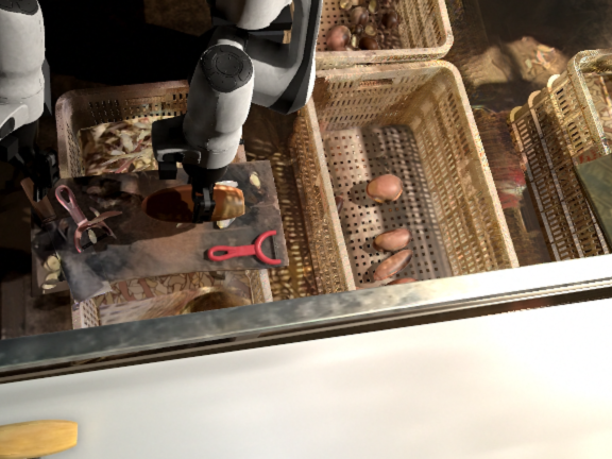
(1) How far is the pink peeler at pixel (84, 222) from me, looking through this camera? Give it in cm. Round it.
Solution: 109
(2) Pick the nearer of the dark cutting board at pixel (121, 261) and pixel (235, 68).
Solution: pixel (235, 68)
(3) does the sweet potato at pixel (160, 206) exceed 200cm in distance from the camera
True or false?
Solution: False
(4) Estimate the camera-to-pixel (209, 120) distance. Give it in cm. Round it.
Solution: 81
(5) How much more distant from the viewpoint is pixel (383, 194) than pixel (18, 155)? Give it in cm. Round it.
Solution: 59
